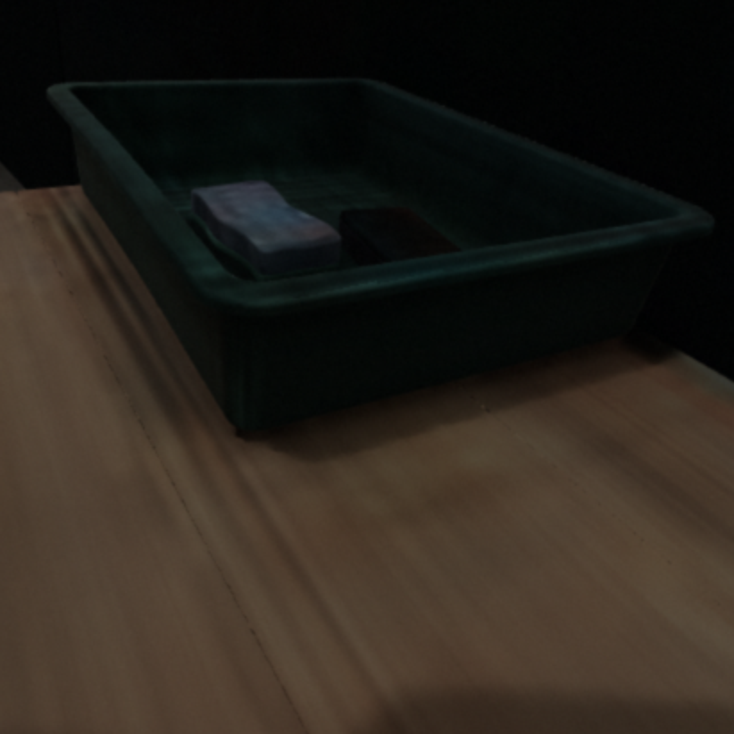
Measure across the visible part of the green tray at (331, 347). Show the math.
True span ≈ 28.0 cm
Opposite edges: (128, 257), (671, 248)
Span in the image = √((671 − 128)² + (257 − 248)²) = 543 px
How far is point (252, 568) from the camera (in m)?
0.225
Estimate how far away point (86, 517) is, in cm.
23.8
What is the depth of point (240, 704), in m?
0.185
